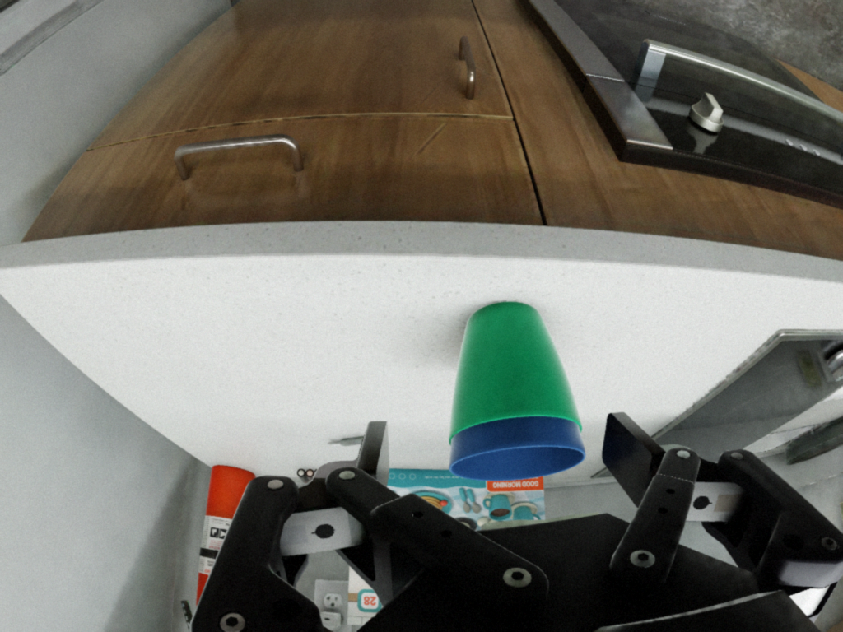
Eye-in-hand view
For the fingers to point straight at the green cup at (523, 365), how much horizontal and vertical travel is needed in cm? Digits only. Use signs: + is right and up.
[2.5, 0.7]
State the lateral offset of the oven knob at (702, 113) with respect to the gripper tips. (in cm) Digits only. Count right as positive.
24.6
What is the distance that the fingertips are from the blue cup at (482, 445) in cm? Digits only.
4.3
Moving forward 60 centimeters along where it's aimed, does the hand stay short of the wooden cabinet door at (369, 75)?
nope
How should I move, left or right, to get my gripper in line with pixel (165, 274)?
left
Give the lateral move that would center the gripper on the wooden cabinet door at (369, 75). (in cm) Digits only. Count right as positive.
-8.4
What is the projected distance from the fingertips to the green cup at (523, 365) along the approach direction in cm? Digits only.
6.0
How would you describe where pixel (300, 256) is, relative to the fingers, on all three gripper axes in cm? Digits only. Positive means right and up and forward.
[-9.7, 6.5, 7.7]
